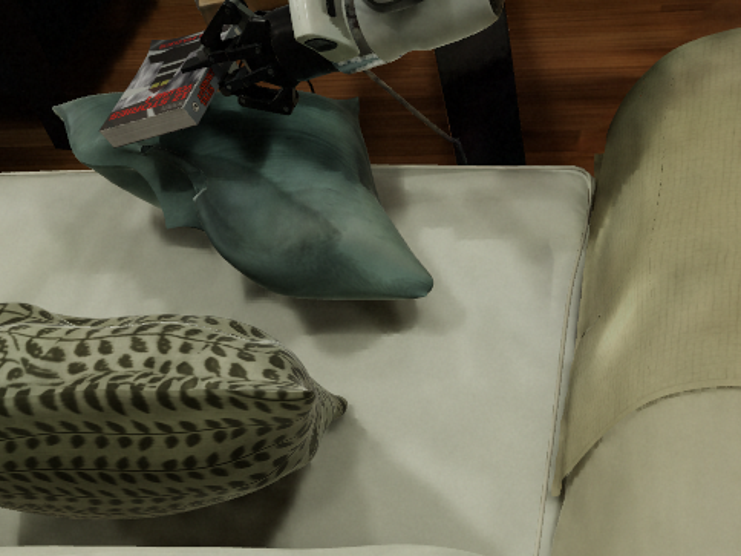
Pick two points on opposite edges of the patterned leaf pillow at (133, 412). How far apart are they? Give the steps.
True span ≈ 18.1 cm
Endpoints: (126, 519), (141, 314)
Span in pixels = √((141 - 126)² + (519 - 314)²) = 206 px
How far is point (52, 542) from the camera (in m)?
1.238
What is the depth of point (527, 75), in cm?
229.5
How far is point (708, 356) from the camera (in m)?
1.007
